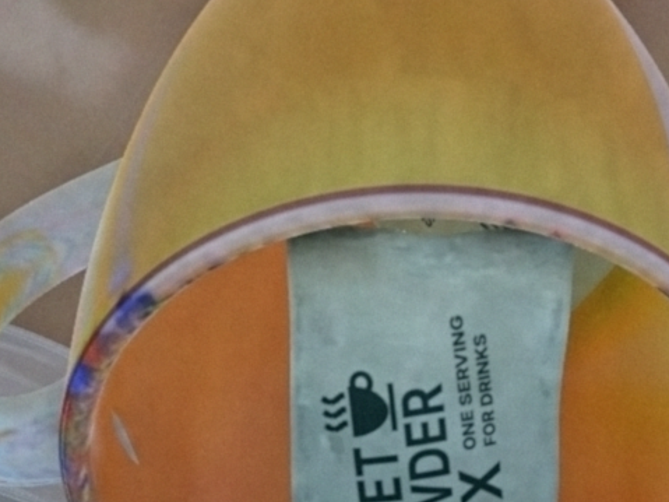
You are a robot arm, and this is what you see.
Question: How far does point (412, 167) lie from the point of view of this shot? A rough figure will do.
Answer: ~0.18 m

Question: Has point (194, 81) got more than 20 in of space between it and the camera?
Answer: no

